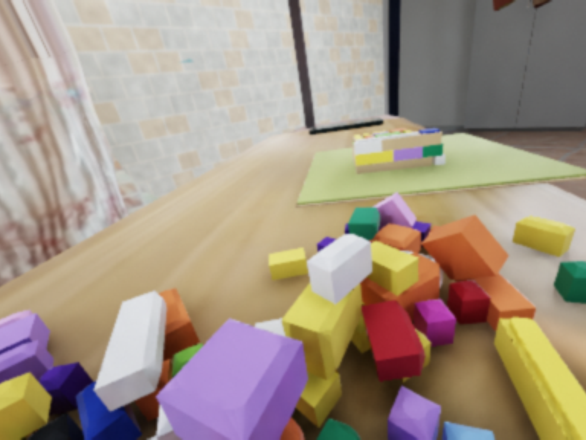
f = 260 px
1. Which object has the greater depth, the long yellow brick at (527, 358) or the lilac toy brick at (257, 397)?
The long yellow brick.
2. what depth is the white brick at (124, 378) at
6.1 cm.
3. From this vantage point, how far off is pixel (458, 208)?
14.6 cm.
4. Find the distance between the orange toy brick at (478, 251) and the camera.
7.3 cm.
